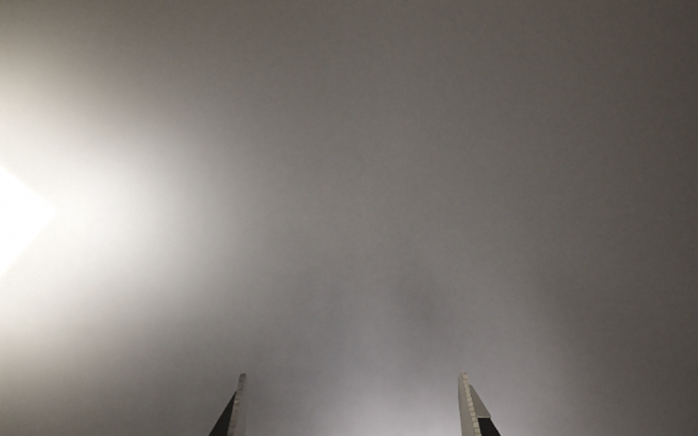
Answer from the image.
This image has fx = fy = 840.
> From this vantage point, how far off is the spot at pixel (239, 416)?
112 mm.
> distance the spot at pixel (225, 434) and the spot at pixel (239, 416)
6 mm.
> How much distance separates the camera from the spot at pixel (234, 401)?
113 mm.
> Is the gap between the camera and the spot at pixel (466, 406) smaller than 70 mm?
No.
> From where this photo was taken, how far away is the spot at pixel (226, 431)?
106 mm.
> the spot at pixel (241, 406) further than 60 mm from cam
Yes.
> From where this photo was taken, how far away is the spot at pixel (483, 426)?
107 mm.
